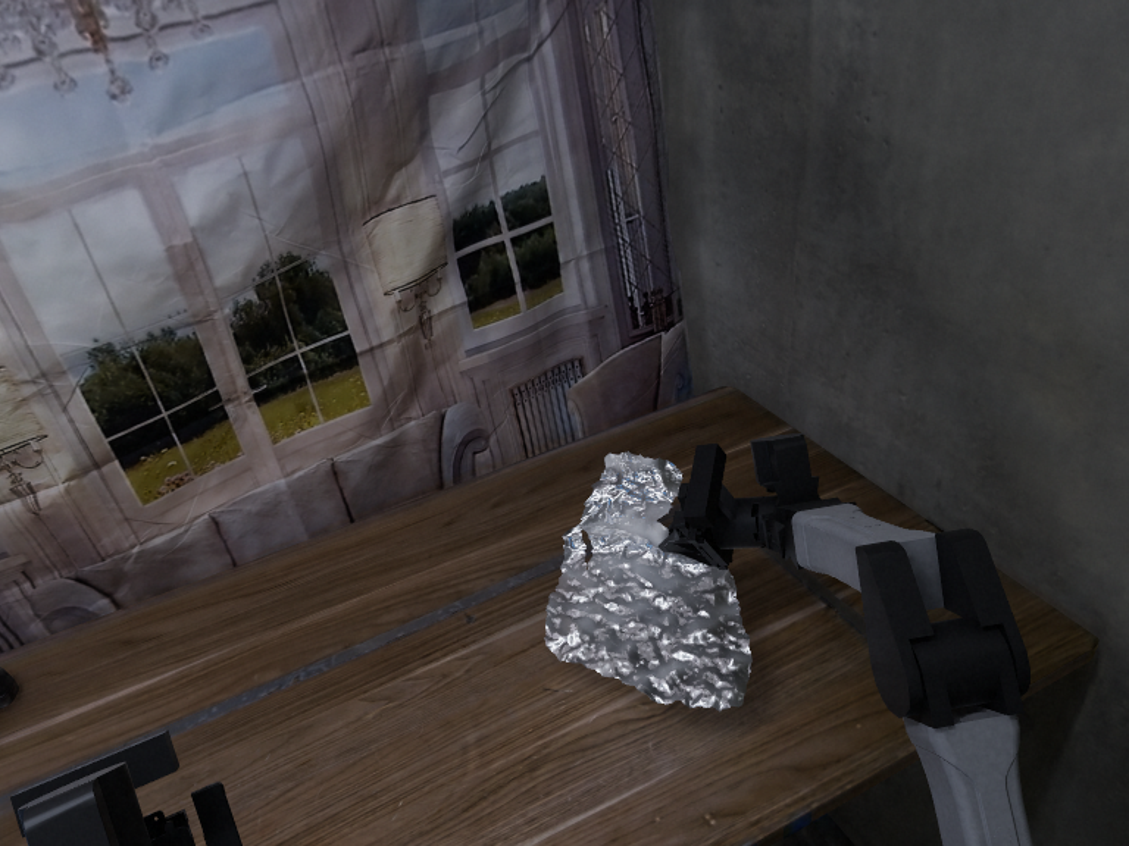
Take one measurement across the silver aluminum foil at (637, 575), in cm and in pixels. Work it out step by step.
Physical span ≈ 22.4 cm
Endpoints: (564, 559), (736, 597)
Apparent span = √((736 - 564)² + (597 - 559)²) = 176 px
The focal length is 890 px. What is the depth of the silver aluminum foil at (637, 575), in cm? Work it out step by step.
Distance = focal length · physical span / apparent span = 890 · 22.4 / 176 = 113.3 cm
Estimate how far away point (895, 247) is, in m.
1.161
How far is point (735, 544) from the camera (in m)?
0.991
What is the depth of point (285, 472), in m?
1.311
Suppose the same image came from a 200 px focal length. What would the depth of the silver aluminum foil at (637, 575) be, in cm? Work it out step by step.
Distance = focal length · physical span / apparent span = 200 · 22.4 / 176 = 25.5 cm
